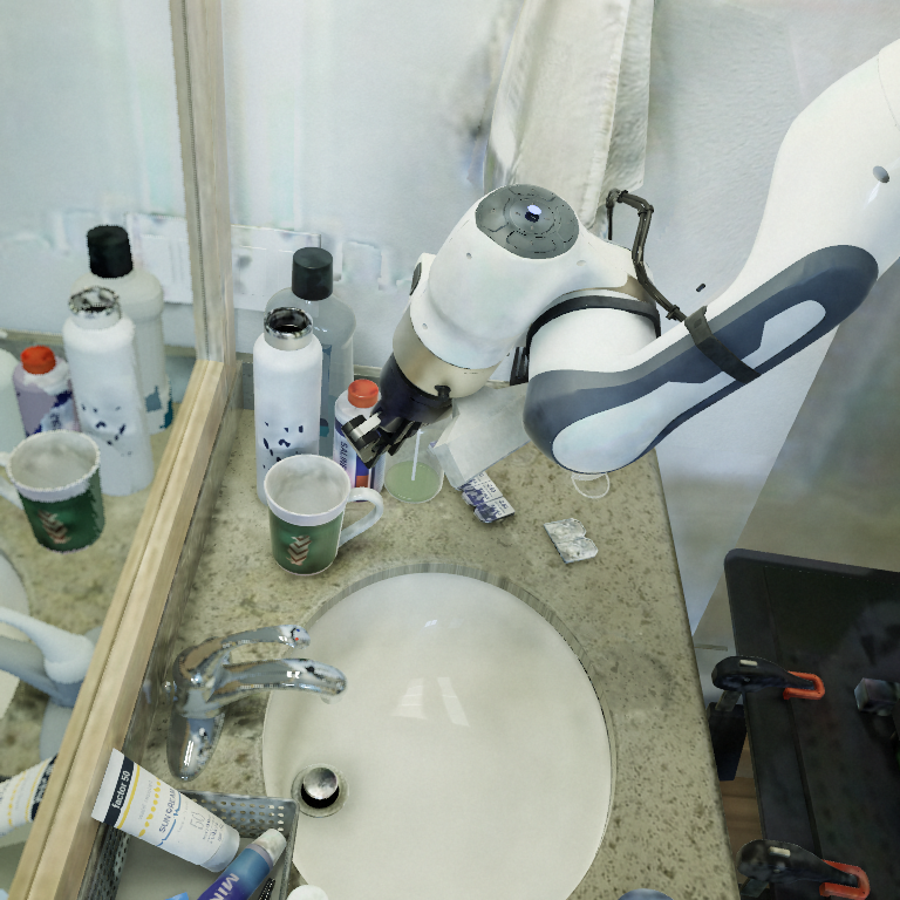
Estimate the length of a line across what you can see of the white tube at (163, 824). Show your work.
True size ≈ 4.5 cm
Endpoints: (154, 845), (178, 792)
Size in pixels = √((178 - 154)² + (845 - 792)²) = 58 px
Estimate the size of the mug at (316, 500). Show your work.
True size ≈ 11.5 cm
Endpoints: (270, 544), (346, 472)
Size in pixels = √((346 - 270)² + (544 - 472)²) = 105 px
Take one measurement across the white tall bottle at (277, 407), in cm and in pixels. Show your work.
True size ≈ 7.0 cm
Endpoints: (254, 407), (319, 407)
Size in pixels = 319 - 254 = 65 px
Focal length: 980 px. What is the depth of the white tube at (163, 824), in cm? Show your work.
Depth = focal length × true size / size in pixels = 980 × 4.5 / 58 = 76.0 cm
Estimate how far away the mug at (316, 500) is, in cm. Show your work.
Depth = focal length × true size / size in pixels = 980 × 11.5 / 105 = 107.3 cm
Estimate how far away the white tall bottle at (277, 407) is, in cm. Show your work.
Depth = focal length × true size / size in pixels = 980 × 7.0 / 65 = 105.5 cm
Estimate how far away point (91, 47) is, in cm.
63.2
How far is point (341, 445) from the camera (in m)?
1.122
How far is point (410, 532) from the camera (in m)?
1.152
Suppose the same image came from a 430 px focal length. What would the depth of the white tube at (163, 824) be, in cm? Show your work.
Depth = focal length × true size / size in pixels = 430 × 4.5 / 58 = 33.4 cm
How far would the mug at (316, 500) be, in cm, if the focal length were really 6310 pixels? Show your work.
Depth = focal length × true size / size in pixels = 6310 × 11.5 / 105 = 691.1 cm
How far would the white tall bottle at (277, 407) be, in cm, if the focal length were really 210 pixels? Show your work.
Depth = focal length × true size / size in pixels = 210 × 7.0 / 65 = 22.6 cm
